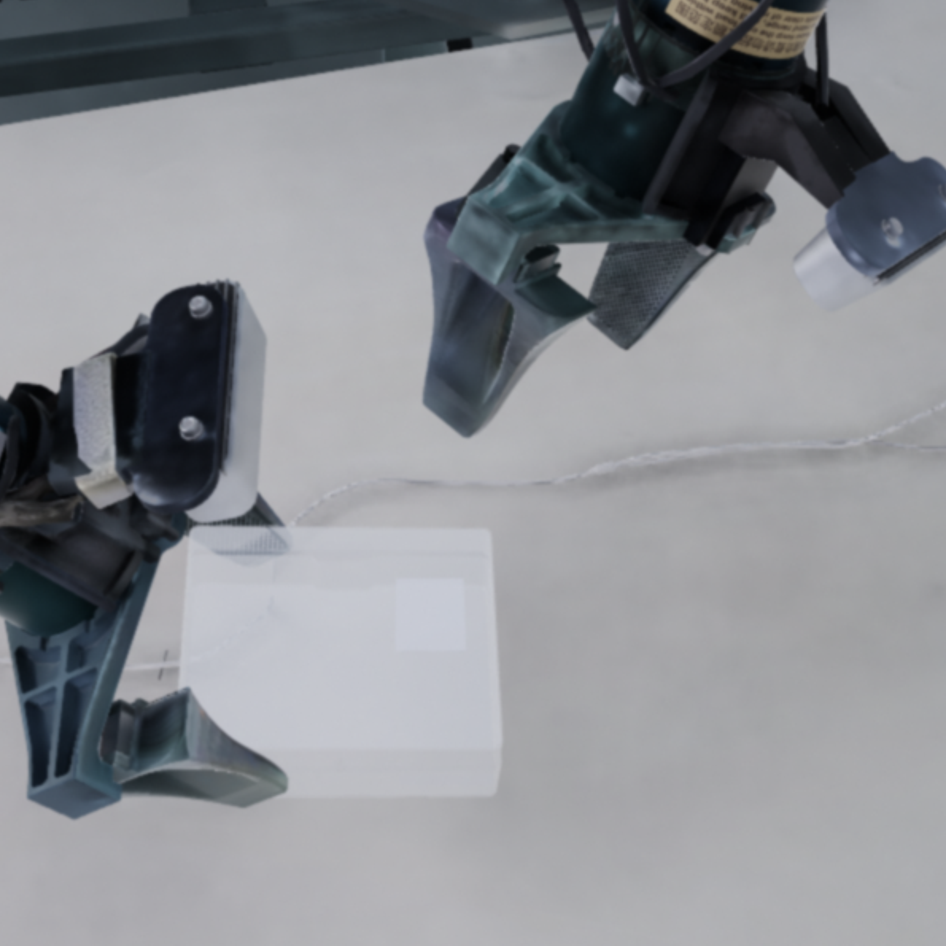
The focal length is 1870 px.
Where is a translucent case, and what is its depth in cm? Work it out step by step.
Pixel: (383, 657)
Opposite edges: (179, 660), (498, 663)
Span in the image = sqrt((498 - 179)**2 + (663 - 660)**2) = 319 px
Real span ~ 10.8 cm
Depth = focal length * real span / span in the image = 1870 * 10.8 / 319 = 63.3 cm
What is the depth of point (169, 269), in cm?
84.5
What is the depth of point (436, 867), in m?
0.665
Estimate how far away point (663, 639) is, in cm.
72.2
